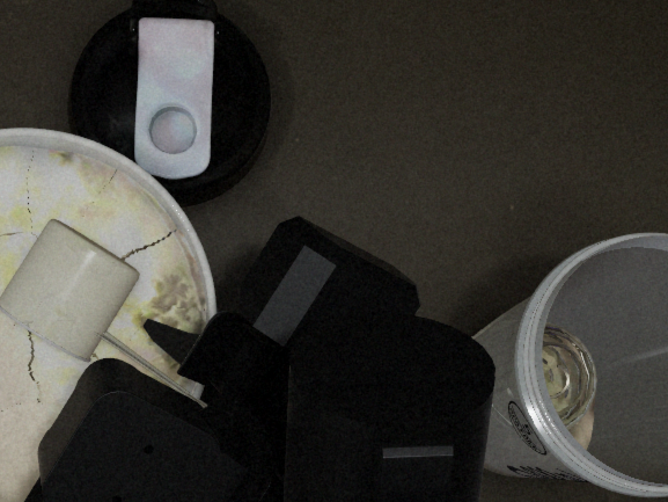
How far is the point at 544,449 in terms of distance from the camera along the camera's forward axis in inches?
21.18

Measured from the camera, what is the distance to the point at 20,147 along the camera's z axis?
0.621 meters

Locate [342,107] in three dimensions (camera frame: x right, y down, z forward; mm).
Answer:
(4, -69, 703)

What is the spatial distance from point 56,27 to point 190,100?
93mm

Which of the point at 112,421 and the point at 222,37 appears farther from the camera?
the point at 222,37

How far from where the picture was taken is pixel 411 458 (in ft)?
1.223

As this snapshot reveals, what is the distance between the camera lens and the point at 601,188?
0.715 m

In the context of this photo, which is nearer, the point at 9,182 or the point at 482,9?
the point at 9,182

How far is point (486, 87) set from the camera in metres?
0.716

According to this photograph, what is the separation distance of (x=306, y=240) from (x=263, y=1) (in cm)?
24.3

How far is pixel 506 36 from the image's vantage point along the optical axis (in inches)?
28.43

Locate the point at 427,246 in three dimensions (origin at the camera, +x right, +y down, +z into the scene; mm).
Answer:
(44, -2, 697)

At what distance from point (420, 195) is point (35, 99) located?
190 mm

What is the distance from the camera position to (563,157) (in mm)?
715

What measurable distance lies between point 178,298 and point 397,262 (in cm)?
12.7

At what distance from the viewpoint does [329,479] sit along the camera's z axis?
395 millimetres

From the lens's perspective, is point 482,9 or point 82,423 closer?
point 82,423
